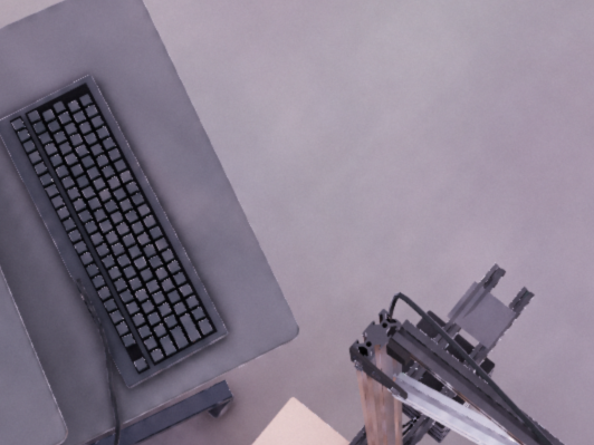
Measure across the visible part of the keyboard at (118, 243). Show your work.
True size ≈ 44.0 cm
Endpoints: (44, 97), (178, 361)
Size in the image = sqrt((178 - 44)^2 + (361 - 97)^2) = 296 px
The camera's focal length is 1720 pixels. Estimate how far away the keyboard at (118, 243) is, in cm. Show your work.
Depth = focal length * true size / size in the image = 1720 * 44.0 / 296 = 255.7 cm
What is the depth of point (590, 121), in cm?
349.6
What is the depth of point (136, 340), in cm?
239.7
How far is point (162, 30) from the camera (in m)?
3.529
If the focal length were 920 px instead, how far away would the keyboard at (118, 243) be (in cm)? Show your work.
Depth = focal length * true size / size in the image = 920 * 44.0 / 296 = 136.8 cm
